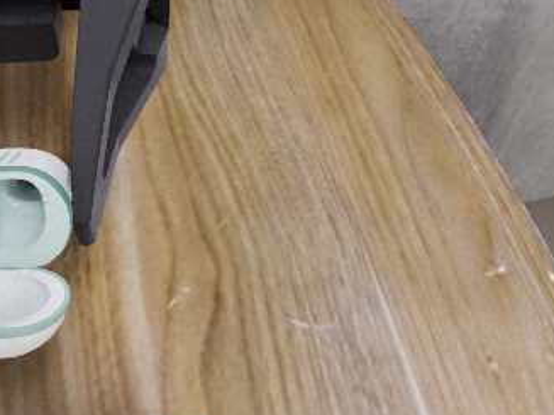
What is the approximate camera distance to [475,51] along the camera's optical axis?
0.934 metres

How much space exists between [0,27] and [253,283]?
150 millimetres

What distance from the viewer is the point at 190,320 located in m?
0.229

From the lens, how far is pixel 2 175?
0.336ft

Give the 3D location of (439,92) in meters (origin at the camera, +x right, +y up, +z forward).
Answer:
(0.107, 0.073, 0.346)

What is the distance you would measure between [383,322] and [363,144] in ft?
0.351

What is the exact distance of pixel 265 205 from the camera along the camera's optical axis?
0.271 metres

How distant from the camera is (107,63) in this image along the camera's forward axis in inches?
4.44

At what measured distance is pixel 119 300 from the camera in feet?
0.749

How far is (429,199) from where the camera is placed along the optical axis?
29.0cm

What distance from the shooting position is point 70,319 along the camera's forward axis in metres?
0.219

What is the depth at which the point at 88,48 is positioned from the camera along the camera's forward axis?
11.2cm

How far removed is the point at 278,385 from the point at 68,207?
139 millimetres

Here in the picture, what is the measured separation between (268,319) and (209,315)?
0.025 m

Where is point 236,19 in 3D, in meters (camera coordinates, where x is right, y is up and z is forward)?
(-0.027, 0.127, 0.359)

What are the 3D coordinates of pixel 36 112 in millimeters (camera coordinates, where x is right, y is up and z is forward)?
(-132, 50, 282)
